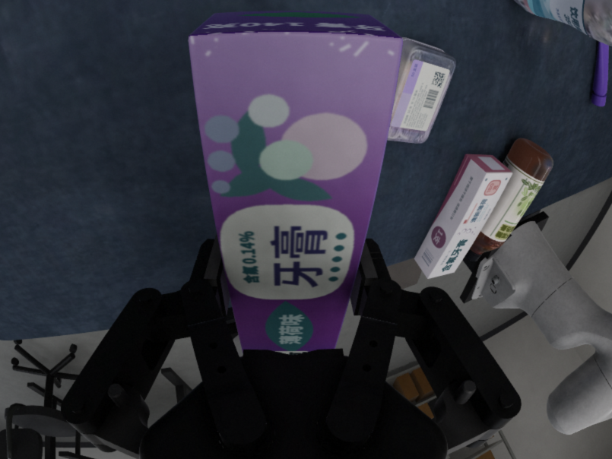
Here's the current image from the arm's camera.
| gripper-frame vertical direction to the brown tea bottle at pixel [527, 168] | Down. |
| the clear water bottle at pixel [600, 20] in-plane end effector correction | 25.6 cm to the right and 14.6 cm up. |
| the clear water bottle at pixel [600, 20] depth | 16.1 cm. |
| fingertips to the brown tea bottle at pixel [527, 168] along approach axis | 20.1 cm. |
